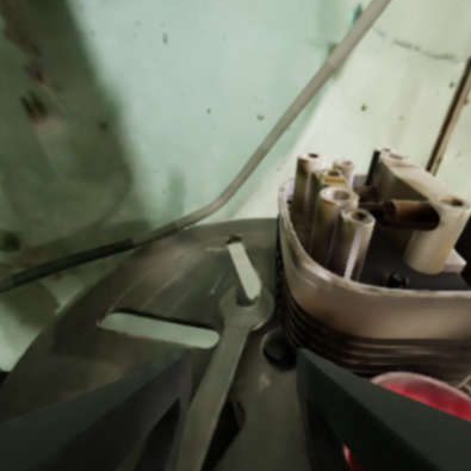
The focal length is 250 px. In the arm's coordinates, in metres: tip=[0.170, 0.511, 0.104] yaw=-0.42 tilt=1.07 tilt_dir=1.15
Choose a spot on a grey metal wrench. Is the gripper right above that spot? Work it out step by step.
Grey metal wrench: at (216, 379)
Going straight down, the gripper lands at: (245, 423)
Gap right in the picture ≈ -0.014 m
Gap up in the picture ≈ 0.014 m
Picture right, in the arm's axes = (cos(yaw), sin(yaw)) = (cos(-0.42), sin(-0.42)) = (0.913, -0.408)
Picture up, in the arm's axes = (-sin(yaw), cos(yaw)) = (0.408, 0.913)
Move = gap right × picture right + gap up × picture up = -0.014 × (0.913, -0.408) + 0.014 × (0.408, 0.913) = (-0.007, 0.018) m
Goal = tip + move = (0.170, 0.511) + (-0.007, 0.018) = (0.163, 0.529) m
Distance to move = √((-0.007)² + 0.018²) = 0.019 m
Lined up (within 0.02 m)? 0.019 < 0.02, so yes
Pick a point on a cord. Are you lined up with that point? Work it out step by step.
Cord: at (284, 122)
Going straight down, the gripper lands at: (245, 423)
Gap right in the picture ≈ 0.028 m
Gap up in the picture ≈ 0.148 m
Picture right, in the arm's axes = (cos(yaw), sin(yaw)) = (cos(-0.42), sin(-0.42)) = (0.913, -0.408)
Picture up, in the arm's axes = (-sin(yaw), cos(yaw)) = (0.408, 0.913)
Move = gap right × picture right + gap up × picture up = 0.028 × (0.913, -0.408) + 0.148 × (0.408, 0.913) = (0.086, 0.124) m
Goal = tip + move = (0.170, 0.511) + (0.086, 0.124) = (0.256, 0.635) m
Distance to move = √(0.086² + 0.124²) = 0.151 m
Lined up (within 0.02 m)? 0.151 ≥ 0.02, so no
